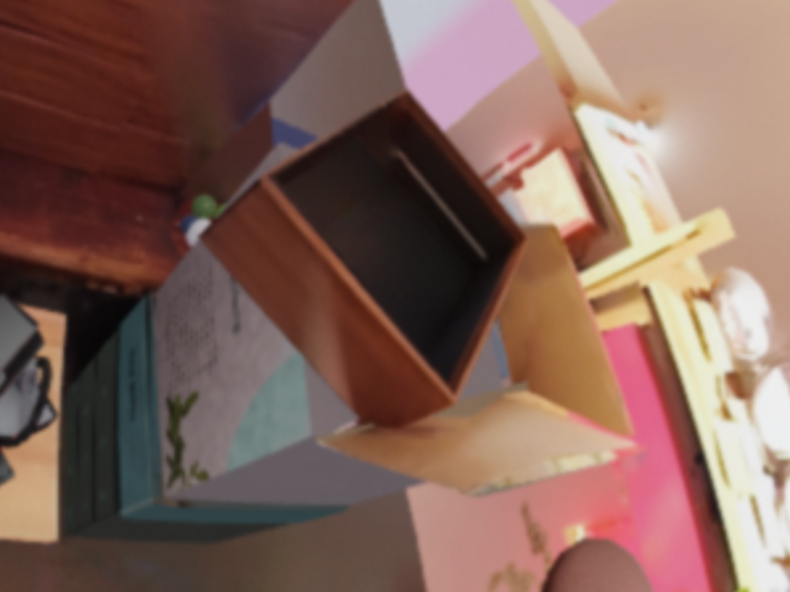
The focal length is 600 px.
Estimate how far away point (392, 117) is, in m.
0.73
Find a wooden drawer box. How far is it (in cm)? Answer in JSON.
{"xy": [360, 299], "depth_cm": 48.0}
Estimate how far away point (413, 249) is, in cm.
72.1
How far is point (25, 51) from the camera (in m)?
0.68
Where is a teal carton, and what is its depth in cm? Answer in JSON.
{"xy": [133, 469], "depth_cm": 79.2}
